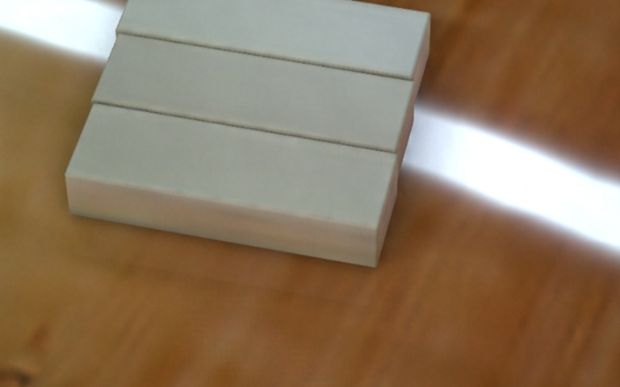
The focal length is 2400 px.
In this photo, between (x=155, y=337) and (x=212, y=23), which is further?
(x=212, y=23)

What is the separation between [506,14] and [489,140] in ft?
0.147

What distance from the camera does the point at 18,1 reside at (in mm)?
621

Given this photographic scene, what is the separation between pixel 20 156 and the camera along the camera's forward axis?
58.5 cm

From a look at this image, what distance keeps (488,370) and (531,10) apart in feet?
0.386

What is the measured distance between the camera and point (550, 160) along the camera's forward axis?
583mm

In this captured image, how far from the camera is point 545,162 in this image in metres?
0.583

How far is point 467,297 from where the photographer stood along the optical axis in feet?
1.819

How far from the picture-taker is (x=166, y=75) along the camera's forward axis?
22.92 inches

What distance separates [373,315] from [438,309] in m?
0.015

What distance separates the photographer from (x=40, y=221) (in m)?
0.571

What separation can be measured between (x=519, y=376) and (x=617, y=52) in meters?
0.108

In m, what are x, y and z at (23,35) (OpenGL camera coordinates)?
(-0.073, 0.040, -0.612)

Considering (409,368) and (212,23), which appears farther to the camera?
(212,23)

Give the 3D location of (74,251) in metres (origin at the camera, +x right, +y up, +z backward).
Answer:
(-0.055, -0.014, -0.564)

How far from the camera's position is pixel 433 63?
1.986 feet
